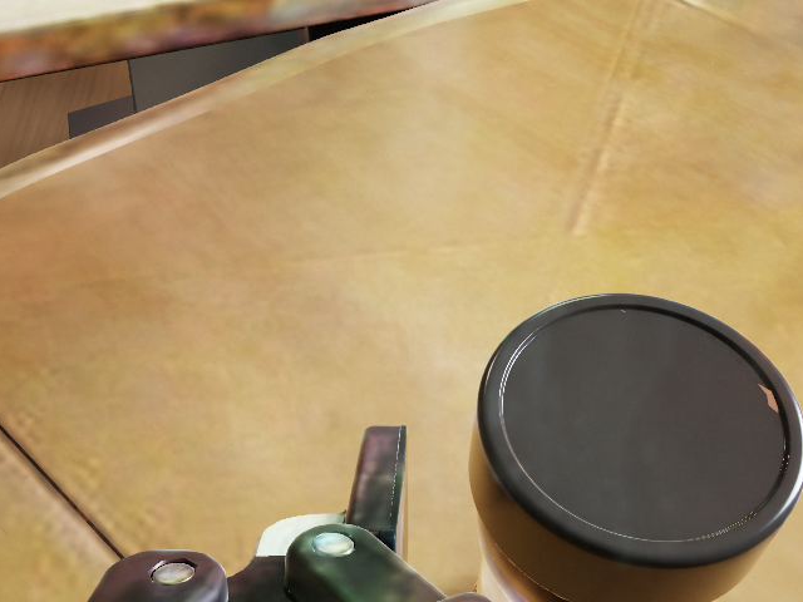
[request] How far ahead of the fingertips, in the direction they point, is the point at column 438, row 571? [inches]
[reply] Approx. 2.6 in.
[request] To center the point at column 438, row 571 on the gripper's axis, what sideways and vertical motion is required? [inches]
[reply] Shift 1.2 in left and 2.6 in down.
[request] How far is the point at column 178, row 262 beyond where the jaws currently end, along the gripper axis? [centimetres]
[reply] 14.9 cm forward.
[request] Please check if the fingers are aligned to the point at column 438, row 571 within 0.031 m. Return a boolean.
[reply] false
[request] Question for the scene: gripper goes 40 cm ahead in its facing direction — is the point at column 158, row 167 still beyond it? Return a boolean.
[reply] false
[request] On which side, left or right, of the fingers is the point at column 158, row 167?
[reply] Left, I think.
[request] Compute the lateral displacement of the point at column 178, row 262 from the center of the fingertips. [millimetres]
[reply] Just about 117 mm left.
